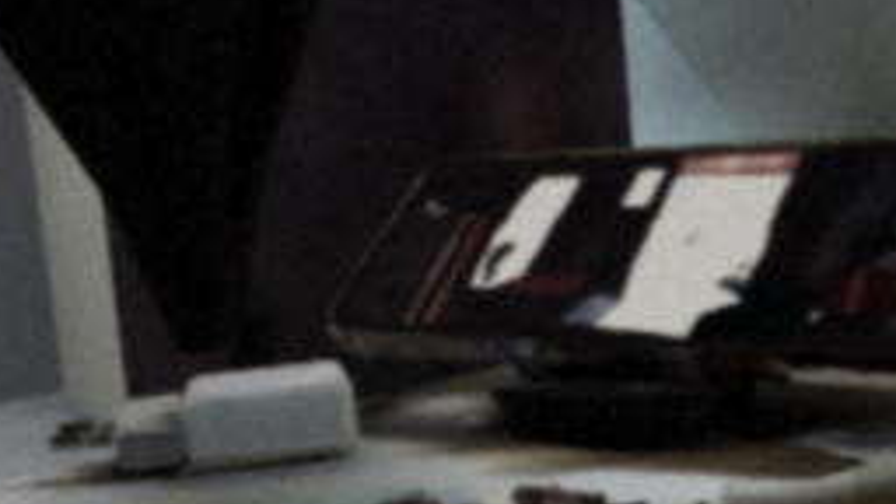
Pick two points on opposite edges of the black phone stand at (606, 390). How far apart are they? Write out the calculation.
Actual size ≈ 6.8 cm
Opposite edges: (490, 385), (752, 397)
Size in pixels = √((752 − 490)² + (397 − 385)²) = 262 px
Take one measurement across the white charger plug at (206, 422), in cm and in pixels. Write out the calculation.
Actual size ≈ 8.0 cm
Opposite edges: (46, 442), (352, 404)
Size in pixels = √((352 − 46)² + (442 − 404)²) = 308 px
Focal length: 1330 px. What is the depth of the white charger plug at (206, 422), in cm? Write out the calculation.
Depth = focal length × actual size / size in pixels = 1330 × 8.0 / 308 = 34.5 cm
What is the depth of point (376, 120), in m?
0.712
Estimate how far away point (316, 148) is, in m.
0.792
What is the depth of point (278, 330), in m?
0.897
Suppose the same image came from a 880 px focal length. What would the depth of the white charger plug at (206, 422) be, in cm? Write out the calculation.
Depth = focal length × actual size / size in pixels = 880 × 8.0 / 308 = 22.9 cm
